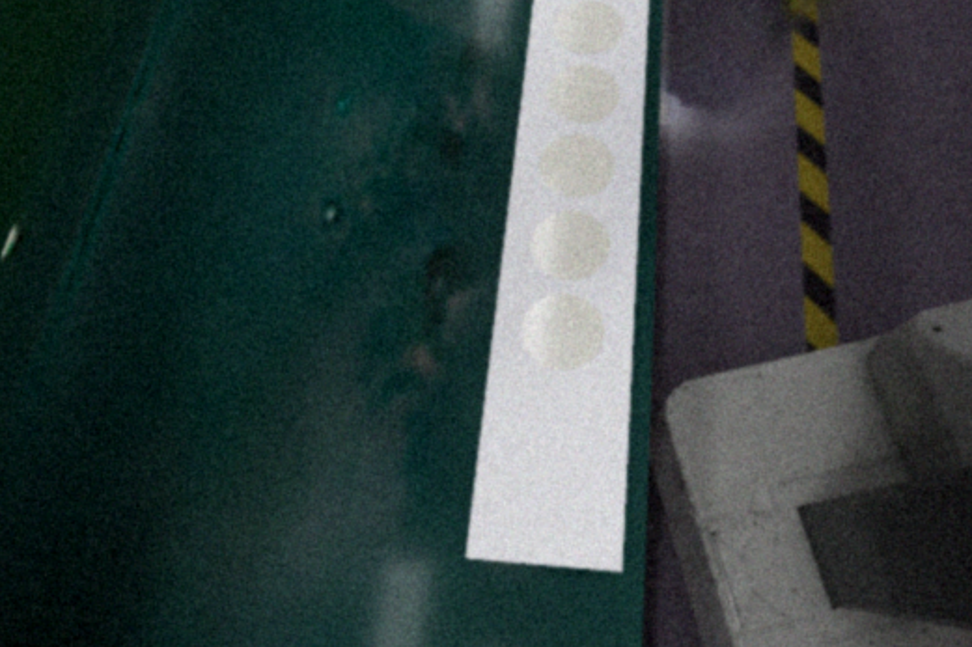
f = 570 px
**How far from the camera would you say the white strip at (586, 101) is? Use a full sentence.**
Seen from the camera, the white strip at (586, 101) lies at a depth of 29.8 cm.

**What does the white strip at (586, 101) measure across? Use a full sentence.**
The real width of the white strip at (586, 101) is roughly 3.8 cm.

